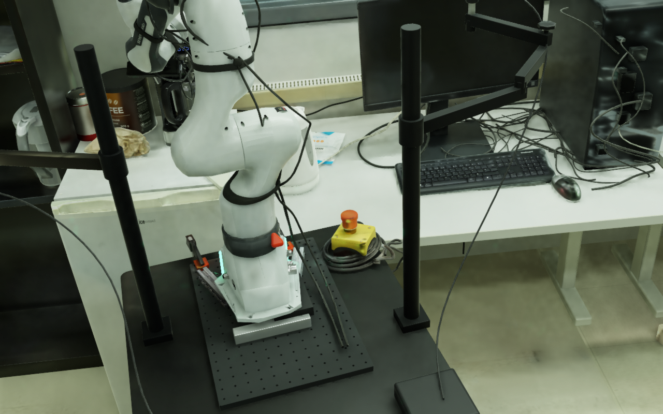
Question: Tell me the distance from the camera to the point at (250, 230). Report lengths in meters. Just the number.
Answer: 1.49

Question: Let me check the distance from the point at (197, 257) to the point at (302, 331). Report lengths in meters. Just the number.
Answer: 0.36

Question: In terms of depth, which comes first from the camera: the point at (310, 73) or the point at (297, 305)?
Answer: point at (297, 305)

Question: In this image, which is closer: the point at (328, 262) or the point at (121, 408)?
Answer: point at (328, 262)

